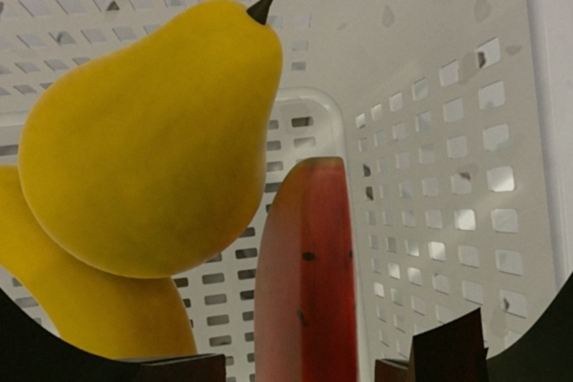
(1) Estimate depth: the spot at pixel <233, 140>.
Solution: 107 millimetres
(2) Give me the in-plane correction for aiming the gripper at the spot at pixel <233, 62>.
Solution: 15 millimetres to the left, 84 millimetres up
(3) In which direction and by how much should the end effector translate sideways to align with the spot at pixel <233, 140>?
Solution: 17 millimetres to the left
(4) How far in the gripper's pointing direction does the spot at pixel <85, 66> lie beyond the fingertips?
Solution: 19 millimetres
(5) In the gripper frame, how far must I translate up or down so I'm aligned with the spot at pixel <233, 140>?
Solution: 64 millimetres up
(6) Along the gripper's forward direction, how far do the fingertips have left to the spot at pixel <233, 62>?
Solution: 7 millimetres
(7) Tell me the sideways distance I'd have to cover to line up with the spot at pixel <85, 66>.
Solution: 59 millimetres to the left
